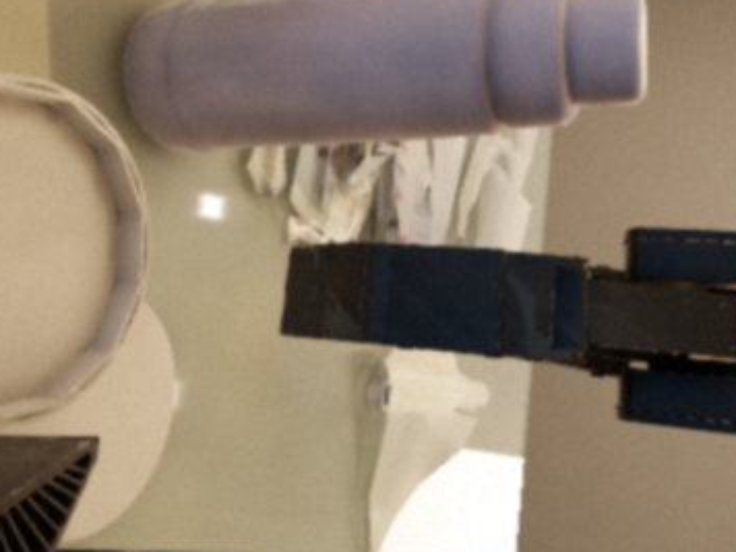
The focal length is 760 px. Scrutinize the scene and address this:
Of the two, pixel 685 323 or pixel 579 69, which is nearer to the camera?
pixel 685 323

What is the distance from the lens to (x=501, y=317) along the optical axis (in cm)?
18.0

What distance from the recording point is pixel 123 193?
249 mm

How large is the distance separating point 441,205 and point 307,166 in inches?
9.87

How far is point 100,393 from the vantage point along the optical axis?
32.5 cm

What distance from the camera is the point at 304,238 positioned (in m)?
0.527

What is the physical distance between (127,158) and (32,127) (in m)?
0.031

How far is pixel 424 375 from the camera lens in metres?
0.704

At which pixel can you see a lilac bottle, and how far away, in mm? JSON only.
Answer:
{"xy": [211, 58], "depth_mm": 335}

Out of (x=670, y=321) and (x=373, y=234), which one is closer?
(x=670, y=321)

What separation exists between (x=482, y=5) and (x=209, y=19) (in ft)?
0.420

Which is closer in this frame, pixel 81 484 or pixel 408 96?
pixel 81 484

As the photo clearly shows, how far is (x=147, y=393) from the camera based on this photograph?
352 mm

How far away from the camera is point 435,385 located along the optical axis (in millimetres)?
688

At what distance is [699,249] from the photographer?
7.89 inches

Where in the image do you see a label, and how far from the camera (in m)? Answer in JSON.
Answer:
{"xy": [495, 216], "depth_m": 0.909}

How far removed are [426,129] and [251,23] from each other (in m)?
0.091

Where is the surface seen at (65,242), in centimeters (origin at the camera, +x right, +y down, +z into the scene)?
(-9.2, -1.1, 23.4)

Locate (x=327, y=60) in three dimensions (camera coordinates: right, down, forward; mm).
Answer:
(-17, -91, 313)
